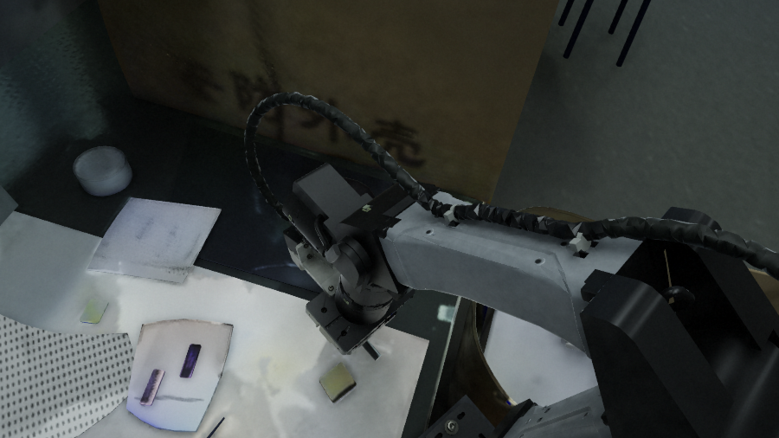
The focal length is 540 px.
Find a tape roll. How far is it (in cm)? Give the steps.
Pixel: (112, 178)
Endpoints: (91, 148), (114, 193)
Apparent size = sqrt((114 - 91)^2 + (193 - 148)^2) = 51 px
Physical size ≈ 7.0 cm
Depth = focal length * physical size / apparent size = 540 * 7.0 / 51 = 74.1 cm
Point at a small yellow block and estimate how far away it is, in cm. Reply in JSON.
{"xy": [340, 388], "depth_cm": 62.5}
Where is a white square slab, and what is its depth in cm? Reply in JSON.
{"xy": [133, 235], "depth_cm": 71.1}
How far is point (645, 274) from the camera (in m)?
0.282
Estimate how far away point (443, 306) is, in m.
0.719
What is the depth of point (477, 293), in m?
0.345
